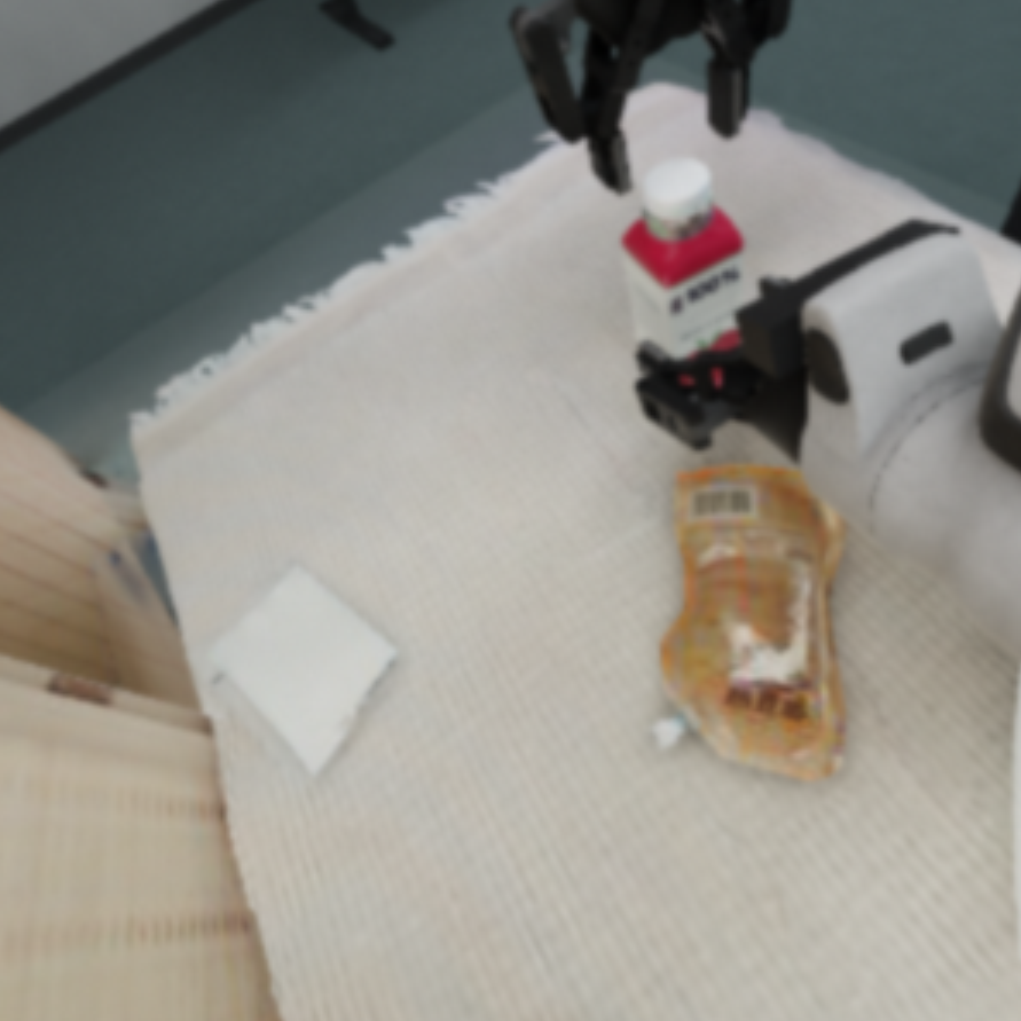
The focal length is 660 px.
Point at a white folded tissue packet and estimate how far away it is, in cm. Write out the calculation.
Pixel: (259, 651)
Opposite edges: (240, 725), (353, 612)
Span in the image = √((353 - 240)² + (725 - 612)²) = 160 px
Physical span ≈ 11.0 cm
Distance = focal length × physical span / span in the image = 660 × 11.0 / 160 = 45.4 cm
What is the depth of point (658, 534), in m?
0.47
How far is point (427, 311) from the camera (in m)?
0.66
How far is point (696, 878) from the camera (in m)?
0.36
